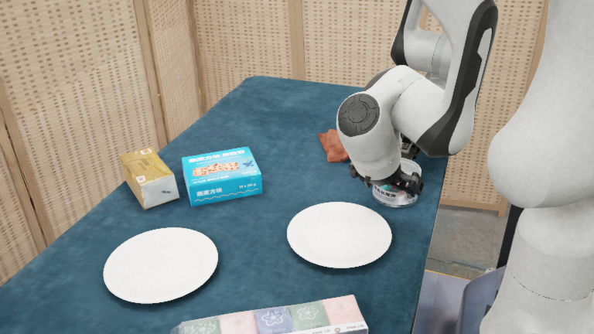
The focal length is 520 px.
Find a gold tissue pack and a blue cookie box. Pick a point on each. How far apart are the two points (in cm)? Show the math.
Gold tissue pack: pixel (157, 189), depth ~ 111.6 cm
Blue cookie box: pixel (212, 175), depth ~ 114.8 cm
Offset in the image plane ~ 11.6 cm
Depth offset = 114.8 - 111.6 = 3.2 cm
Straight-line distance = sqrt(offset in the image plane**2 + depth offset**2) = sqrt(11.6**2 + 3.2**2) = 12.0 cm
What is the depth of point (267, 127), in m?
1.458
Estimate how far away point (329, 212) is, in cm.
109.7
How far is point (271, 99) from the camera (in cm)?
163.0
